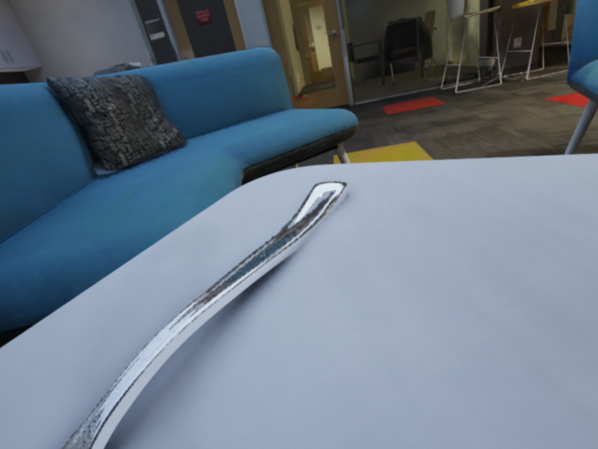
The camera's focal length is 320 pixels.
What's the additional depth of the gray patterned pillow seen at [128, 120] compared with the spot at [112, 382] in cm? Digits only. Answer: 111.7
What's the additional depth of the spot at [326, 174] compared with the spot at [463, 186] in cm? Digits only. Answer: 4.7
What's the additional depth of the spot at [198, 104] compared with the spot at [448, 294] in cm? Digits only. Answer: 144.0
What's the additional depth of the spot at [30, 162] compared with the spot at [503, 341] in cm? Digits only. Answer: 82.4
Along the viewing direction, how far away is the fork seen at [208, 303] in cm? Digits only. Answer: 7.9
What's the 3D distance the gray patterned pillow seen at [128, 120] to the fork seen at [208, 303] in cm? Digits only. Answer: 133.2
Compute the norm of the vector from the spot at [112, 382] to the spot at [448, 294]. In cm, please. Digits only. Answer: 8.1
